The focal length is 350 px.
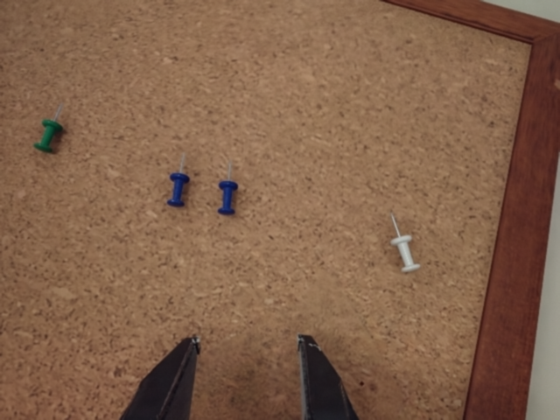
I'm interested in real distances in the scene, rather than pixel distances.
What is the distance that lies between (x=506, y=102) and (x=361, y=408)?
5.76 inches

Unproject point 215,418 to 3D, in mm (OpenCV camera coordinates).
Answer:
(-21, 68, 115)

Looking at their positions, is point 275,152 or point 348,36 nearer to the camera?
point 275,152

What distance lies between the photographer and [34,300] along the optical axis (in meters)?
0.128

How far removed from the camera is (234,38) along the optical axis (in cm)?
17.5

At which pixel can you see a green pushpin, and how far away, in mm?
[51, 128], 149 mm

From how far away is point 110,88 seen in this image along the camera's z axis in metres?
0.163

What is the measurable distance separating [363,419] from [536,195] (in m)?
0.110

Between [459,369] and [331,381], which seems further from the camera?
[459,369]

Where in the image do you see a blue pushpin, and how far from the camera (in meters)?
(230, 187), 0.140 meters

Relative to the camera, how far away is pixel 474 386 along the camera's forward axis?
0.118m

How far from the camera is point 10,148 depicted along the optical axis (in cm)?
15.1

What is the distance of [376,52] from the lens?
6.82 inches

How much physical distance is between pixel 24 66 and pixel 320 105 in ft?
0.463

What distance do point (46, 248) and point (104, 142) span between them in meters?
0.049

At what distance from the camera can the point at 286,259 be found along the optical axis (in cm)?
13.5

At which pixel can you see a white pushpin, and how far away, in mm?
[407, 255], 131 mm

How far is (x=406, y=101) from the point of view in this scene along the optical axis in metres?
0.163

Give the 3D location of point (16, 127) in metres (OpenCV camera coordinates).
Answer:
(-0.116, -0.036, 0.155)

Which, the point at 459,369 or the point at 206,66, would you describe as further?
the point at 206,66
